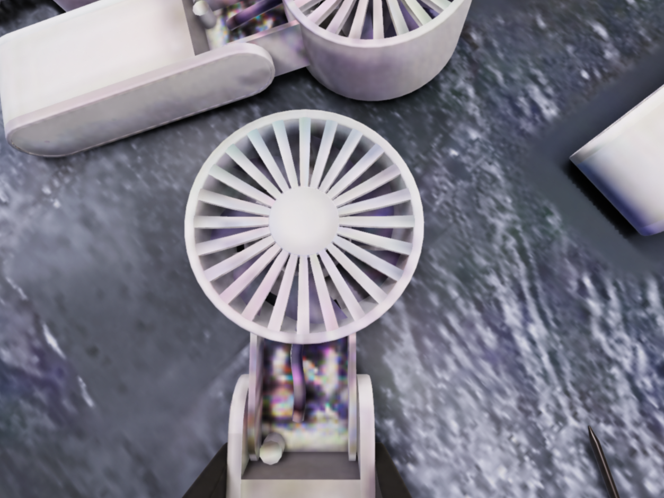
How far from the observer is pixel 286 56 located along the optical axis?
0.139m

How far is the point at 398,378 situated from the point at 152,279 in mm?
98

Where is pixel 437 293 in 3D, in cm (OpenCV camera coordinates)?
(3.9, 1.6, 14.0)

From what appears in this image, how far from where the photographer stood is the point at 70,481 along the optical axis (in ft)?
0.435

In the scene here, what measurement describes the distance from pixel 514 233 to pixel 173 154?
0.135m

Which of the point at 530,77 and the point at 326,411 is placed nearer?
the point at 326,411

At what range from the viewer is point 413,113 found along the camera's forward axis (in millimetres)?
153

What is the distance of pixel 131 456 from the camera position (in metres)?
0.133

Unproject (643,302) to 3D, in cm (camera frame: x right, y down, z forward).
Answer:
(11.2, 1.9, 13.8)

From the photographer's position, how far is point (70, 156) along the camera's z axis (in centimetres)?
15.4

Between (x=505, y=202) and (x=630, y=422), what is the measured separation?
8.6cm

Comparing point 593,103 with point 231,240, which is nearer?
point 231,240

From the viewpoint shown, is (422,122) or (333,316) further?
(422,122)

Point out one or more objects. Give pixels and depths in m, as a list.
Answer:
- white fan (288, 236): 0.104 m

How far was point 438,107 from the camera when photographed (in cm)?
15.3

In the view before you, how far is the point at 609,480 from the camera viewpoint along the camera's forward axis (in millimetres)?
121

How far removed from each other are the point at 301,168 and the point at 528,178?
9.3cm

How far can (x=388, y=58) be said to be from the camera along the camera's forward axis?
125 mm
